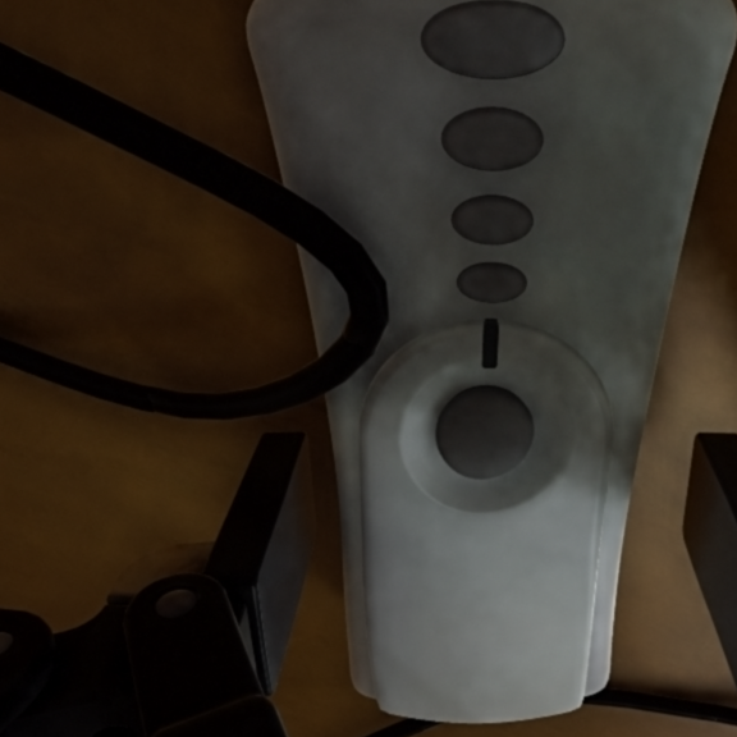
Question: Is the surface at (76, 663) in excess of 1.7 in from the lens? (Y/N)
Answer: Y

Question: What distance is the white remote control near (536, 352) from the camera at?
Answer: around 4.4 in

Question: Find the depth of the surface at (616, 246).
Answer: around 4.2 in

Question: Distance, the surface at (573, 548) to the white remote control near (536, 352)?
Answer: around 1.4 in

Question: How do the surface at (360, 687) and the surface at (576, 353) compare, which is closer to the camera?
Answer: the surface at (576, 353)

